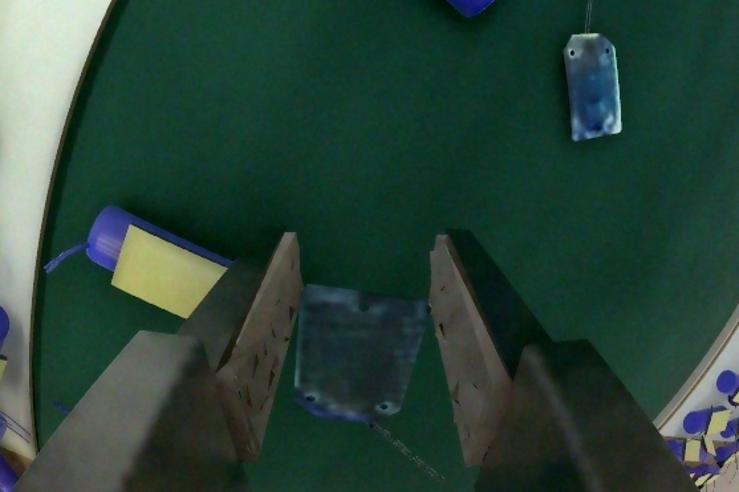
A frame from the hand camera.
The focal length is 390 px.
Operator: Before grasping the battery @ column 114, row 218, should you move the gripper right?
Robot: nope
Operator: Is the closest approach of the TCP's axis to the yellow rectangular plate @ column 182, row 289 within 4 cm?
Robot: nope
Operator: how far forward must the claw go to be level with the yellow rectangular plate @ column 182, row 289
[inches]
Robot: 0.7 in more.
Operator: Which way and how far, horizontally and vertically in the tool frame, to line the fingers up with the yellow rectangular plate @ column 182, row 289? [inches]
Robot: The gripper should go 2.0 in to the left and 0.7 in down.
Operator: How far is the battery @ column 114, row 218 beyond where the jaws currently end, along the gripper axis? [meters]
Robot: 0.025 m along the approach axis.
